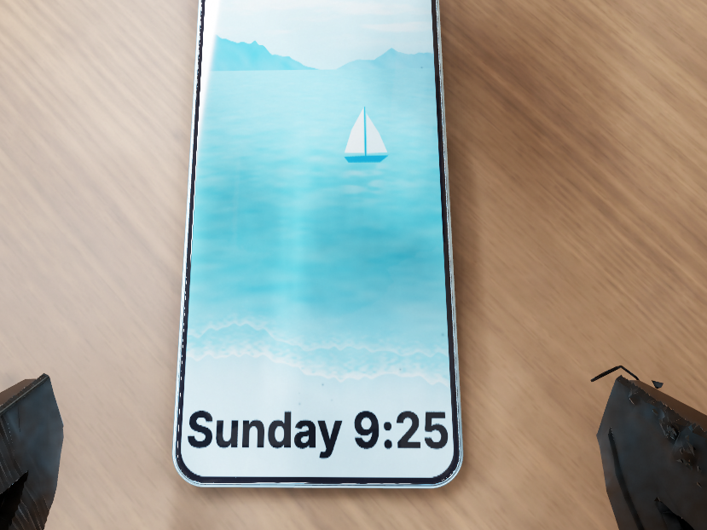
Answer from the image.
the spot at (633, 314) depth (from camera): 6.1 inches.
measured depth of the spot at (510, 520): 5.6 inches.
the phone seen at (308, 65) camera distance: 6.1 inches.
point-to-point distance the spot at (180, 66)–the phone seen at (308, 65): 1.6 inches.
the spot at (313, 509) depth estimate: 5.5 inches.
